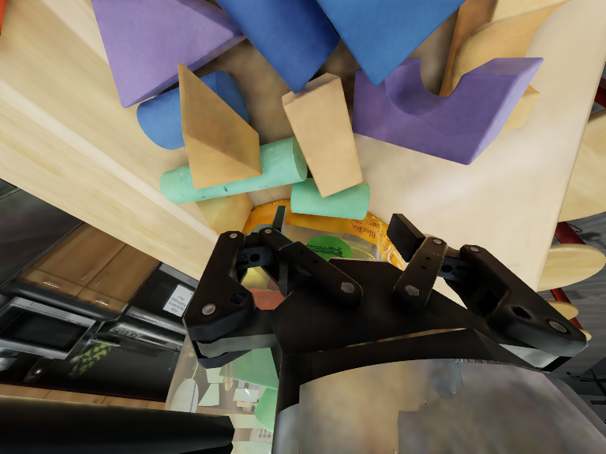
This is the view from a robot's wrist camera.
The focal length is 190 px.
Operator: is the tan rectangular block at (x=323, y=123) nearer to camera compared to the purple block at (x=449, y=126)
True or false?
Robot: False
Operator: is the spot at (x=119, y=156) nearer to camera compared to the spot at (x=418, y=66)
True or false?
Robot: False
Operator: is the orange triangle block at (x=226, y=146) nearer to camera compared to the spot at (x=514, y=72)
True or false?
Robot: False
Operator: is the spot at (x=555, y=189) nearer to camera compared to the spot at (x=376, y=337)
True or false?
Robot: False
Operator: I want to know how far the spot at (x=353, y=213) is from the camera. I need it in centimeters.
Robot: The distance from the camera to the spot at (x=353, y=213) is 18.6cm.
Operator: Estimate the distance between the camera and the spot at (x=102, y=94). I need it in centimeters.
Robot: The camera is separated from the spot at (x=102, y=94) by 17.2cm.
